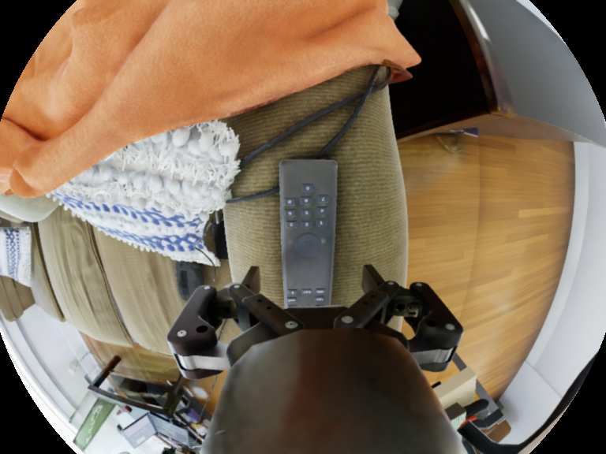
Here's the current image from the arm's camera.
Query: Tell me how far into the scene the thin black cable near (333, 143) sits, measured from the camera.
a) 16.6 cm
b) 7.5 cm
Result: a
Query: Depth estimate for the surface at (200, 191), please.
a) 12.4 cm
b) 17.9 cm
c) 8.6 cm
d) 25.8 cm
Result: b
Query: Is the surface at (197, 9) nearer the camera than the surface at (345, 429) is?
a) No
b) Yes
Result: a
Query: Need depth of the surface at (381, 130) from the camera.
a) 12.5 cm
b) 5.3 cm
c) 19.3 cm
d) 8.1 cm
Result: c
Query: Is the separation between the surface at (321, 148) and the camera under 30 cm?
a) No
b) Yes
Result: b
